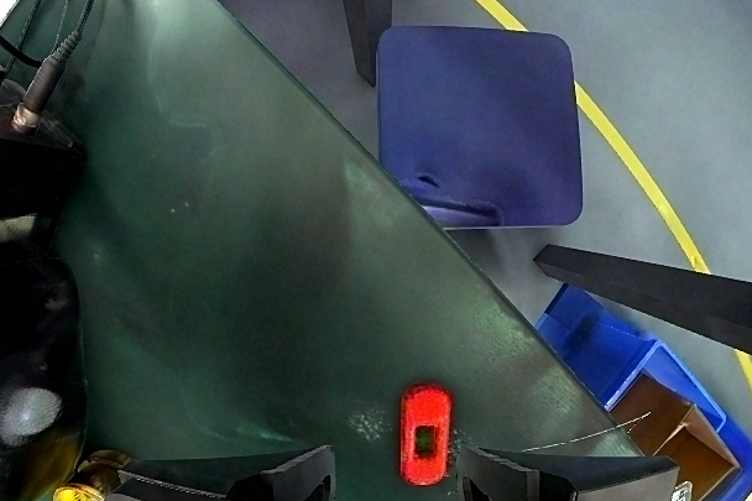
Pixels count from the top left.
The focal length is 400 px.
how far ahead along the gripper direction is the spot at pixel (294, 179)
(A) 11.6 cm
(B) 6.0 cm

B

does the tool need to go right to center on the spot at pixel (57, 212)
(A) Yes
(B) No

B

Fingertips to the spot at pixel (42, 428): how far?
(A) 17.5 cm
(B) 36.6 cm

A

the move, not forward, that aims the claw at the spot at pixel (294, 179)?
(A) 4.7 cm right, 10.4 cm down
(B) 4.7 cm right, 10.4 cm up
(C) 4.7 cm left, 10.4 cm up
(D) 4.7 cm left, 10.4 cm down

C

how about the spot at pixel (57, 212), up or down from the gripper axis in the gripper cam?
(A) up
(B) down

A

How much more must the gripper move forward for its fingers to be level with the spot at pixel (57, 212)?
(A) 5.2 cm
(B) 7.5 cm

A

